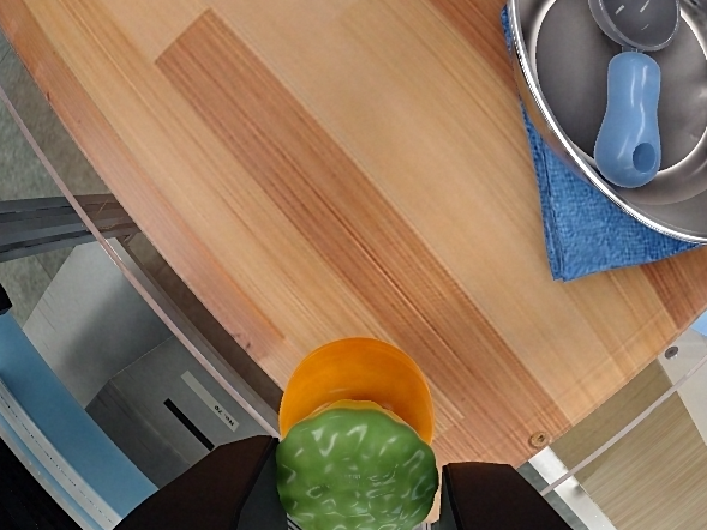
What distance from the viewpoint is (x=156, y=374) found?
0.453 meters

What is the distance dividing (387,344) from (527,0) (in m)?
0.123

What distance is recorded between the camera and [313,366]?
0.103 metres

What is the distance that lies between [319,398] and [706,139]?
16.4cm

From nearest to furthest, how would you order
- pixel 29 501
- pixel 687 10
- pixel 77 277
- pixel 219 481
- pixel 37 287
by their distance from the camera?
pixel 219 481, pixel 687 10, pixel 29 501, pixel 77 277, pixel 37 287

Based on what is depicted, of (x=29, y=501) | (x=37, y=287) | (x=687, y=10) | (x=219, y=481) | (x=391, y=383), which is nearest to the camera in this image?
(x=219, y=481)

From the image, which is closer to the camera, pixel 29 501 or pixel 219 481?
pixel 219 481

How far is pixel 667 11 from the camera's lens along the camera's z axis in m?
0.118

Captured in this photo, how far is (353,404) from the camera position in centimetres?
8.5

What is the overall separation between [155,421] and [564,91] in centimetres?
42.8

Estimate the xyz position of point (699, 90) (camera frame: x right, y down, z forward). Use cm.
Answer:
(12.9, -6.9, 13.2)

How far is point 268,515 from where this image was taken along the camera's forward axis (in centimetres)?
7.1

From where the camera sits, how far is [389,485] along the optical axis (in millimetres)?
75

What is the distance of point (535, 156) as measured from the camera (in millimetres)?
149

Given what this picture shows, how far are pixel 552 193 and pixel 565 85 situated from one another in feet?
0.127

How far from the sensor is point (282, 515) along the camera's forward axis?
0.081m

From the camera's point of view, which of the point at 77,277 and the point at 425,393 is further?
the point at 77,277

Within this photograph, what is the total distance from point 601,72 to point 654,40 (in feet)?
0.078

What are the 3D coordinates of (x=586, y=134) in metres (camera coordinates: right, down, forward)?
(0.080, -0.046, 0.141)

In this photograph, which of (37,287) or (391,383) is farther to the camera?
(37,287)

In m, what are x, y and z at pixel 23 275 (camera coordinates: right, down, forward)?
(-0.667, 0.013, 0.769)

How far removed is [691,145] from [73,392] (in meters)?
0.729

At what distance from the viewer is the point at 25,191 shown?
0.740m
